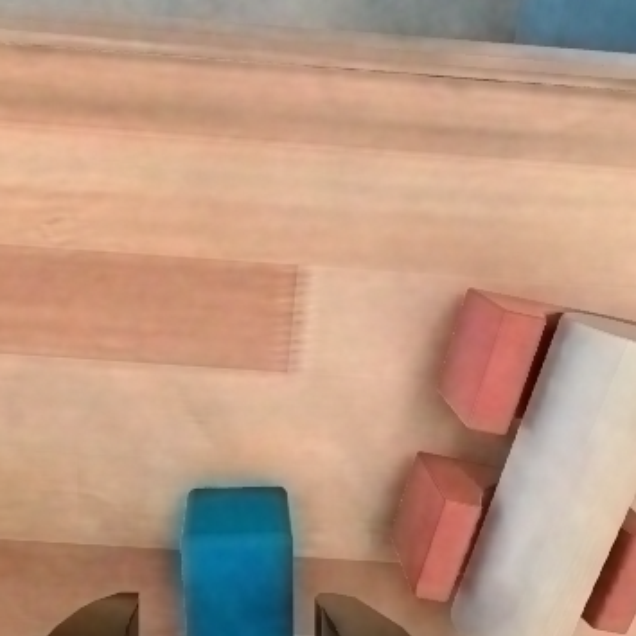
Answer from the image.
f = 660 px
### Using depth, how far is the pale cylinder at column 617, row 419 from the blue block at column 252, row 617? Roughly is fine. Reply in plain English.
Estimated: 10 cm.

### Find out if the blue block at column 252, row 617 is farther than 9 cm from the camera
Yep.

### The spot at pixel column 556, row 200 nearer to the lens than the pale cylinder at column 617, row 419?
Nope.

